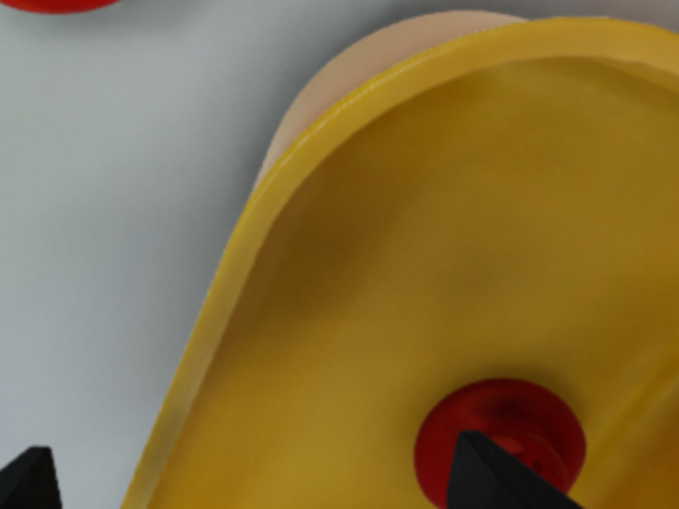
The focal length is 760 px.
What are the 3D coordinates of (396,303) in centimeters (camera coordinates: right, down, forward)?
(1.4, 1.4, 20.5)

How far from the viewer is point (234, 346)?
20.5 cm

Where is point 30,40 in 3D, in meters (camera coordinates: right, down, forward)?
(-0.068, -0.046, 0.164)

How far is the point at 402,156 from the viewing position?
18.5 cm

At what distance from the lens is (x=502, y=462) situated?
9.7cm

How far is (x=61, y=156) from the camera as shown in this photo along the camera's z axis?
0.580 feet

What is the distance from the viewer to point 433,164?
188 mm

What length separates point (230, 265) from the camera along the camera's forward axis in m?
0.122

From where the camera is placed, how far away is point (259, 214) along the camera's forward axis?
0.388ft

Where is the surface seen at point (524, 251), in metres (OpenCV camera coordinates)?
(0.046, 0.000, 0.203)

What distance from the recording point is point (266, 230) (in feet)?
0.392

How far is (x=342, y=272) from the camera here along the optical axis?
199 mm
